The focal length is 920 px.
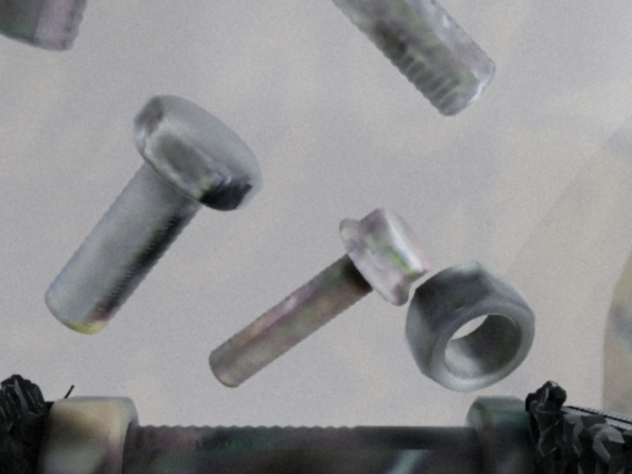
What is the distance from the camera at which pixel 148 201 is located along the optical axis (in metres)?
0.121

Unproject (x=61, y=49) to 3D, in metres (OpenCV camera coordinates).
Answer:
(-0.033, -0.024, 0.123)

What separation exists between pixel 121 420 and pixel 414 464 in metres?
0.031

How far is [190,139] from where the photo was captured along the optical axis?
115 millimetres

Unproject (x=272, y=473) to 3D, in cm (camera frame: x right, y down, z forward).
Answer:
(-0.4, 2.5, 9.6)

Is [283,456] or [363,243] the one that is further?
[363,243]

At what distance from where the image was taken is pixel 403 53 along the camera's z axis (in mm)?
118

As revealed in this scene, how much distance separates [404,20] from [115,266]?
0.050 meters

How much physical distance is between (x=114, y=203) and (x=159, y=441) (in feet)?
0.129

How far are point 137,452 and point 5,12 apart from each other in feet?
0.191

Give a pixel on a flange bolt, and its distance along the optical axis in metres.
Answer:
(379, 257), 0.120 metres

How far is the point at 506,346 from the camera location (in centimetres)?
12.6

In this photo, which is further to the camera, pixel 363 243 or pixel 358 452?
pixel 363 243

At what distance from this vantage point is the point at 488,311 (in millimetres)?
118

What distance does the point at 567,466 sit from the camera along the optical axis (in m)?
0.081

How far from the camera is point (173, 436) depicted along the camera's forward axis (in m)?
0.098

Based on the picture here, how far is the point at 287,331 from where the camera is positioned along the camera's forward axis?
0.127m

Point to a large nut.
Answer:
(452, 287)
